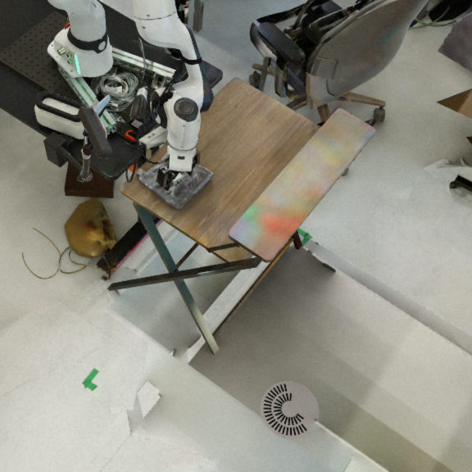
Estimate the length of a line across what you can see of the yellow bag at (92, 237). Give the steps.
Real size ≈ 21.4 cm
Edges: (65, 233), (116, 241)
Size in pixels = √((116 - 65)² + (241 - 233)²) = 52 px
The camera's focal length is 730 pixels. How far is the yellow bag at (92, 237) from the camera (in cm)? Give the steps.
Distance from the camera = focal length · real size / size in pixels = 730 · 21.4 / 52 = 300.4 cm
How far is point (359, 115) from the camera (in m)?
3.469
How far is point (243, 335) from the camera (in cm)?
279.6
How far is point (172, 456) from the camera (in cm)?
252.5
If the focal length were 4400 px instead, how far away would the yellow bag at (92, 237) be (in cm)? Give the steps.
Distance from the camera = focal length · real size / size in pixels = 4400 · 21.4 / 52 = 1810.8 cm
